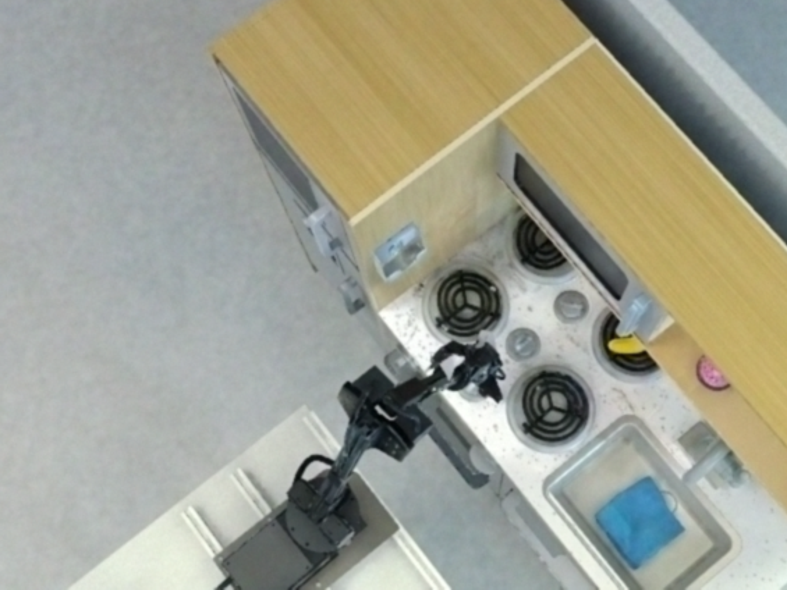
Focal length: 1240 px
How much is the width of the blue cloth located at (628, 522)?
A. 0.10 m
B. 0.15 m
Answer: A
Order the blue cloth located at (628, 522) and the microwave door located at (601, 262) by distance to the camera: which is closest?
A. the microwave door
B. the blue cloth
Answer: A
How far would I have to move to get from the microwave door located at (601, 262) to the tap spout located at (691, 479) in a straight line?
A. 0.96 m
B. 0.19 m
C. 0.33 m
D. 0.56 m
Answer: C
